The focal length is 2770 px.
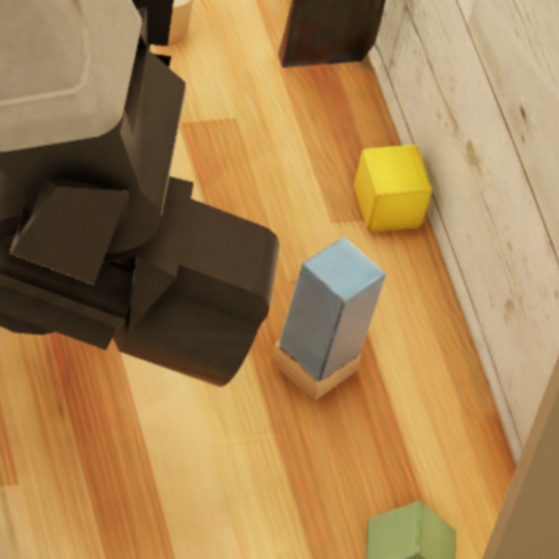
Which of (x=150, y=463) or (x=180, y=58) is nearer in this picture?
(x=150, y=463)

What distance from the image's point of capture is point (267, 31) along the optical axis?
142.5 centimetres

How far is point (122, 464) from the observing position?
1.247m

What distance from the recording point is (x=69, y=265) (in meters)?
1.074

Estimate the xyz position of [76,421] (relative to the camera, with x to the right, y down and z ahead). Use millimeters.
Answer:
(-92, 64, 1258)

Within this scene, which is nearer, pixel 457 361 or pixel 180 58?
pixel 457 361

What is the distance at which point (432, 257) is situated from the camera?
4.424 feet

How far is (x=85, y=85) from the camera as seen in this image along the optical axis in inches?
39.70

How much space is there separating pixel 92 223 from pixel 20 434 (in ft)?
0.719

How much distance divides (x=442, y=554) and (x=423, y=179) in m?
0.200

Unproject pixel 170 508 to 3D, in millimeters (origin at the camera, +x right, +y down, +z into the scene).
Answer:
(-49, 102, 1237)

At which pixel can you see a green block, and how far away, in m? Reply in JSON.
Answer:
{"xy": [389, 541], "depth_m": 1.231}

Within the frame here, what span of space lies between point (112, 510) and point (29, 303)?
15.3cm

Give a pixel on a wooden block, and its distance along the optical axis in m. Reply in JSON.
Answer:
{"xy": [319, 388], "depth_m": 1.277}

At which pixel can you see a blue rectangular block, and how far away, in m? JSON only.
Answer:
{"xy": [349, 286], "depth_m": 1.233}

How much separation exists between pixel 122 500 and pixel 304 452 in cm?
8.9

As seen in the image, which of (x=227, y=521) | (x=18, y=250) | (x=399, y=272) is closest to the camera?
(x=18, y=250)

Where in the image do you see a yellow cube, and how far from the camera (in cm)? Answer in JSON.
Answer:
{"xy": [404, 201], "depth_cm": 133.8}

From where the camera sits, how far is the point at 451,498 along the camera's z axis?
126.2 cm

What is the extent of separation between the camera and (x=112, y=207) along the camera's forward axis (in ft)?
3.443

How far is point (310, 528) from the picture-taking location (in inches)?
48.86
